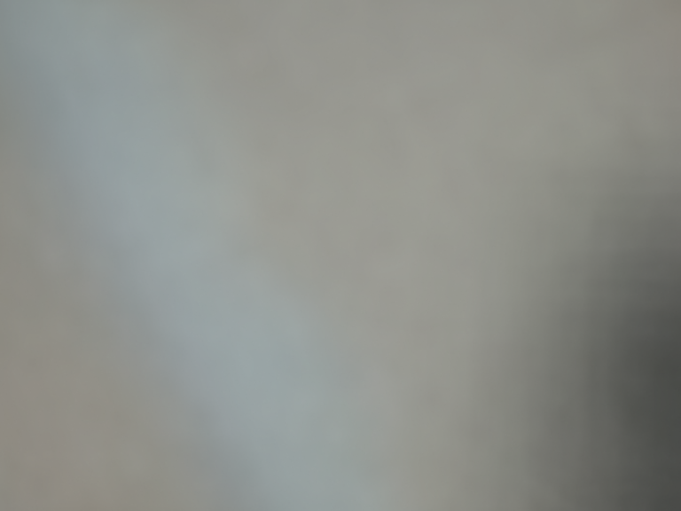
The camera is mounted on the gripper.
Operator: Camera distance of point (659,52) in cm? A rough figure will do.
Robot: It's about 9 cm away.
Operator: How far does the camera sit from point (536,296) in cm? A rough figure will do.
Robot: Around 9 cm.
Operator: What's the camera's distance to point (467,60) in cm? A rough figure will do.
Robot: 9 cm or so.
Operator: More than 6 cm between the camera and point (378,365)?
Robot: Yes.
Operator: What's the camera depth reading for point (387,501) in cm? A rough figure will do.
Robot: Somewhere near 9 cm.
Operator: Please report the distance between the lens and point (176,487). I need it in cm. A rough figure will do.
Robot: 9 cm or so.
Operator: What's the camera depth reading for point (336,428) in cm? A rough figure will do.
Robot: 9 cm.
